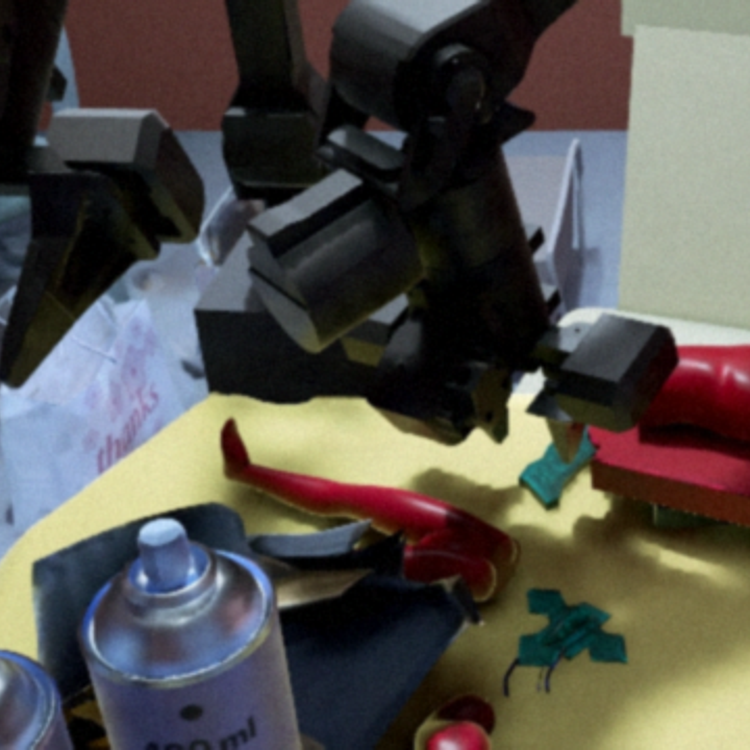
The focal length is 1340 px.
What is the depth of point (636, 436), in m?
0.77
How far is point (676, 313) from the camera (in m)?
1.58
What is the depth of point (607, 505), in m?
0.78
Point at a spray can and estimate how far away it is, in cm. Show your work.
Location: (188, 663)
Opposite edges: (83, 658), (279, 626)
Span in pixels = √((279 − 83)² + (658 − 626)²) = 199 px
True span ≈ 6.6 cm
Depth = focal length × true span / span in pixels = 1340 × 6.6 / 199 = 44.4 cm
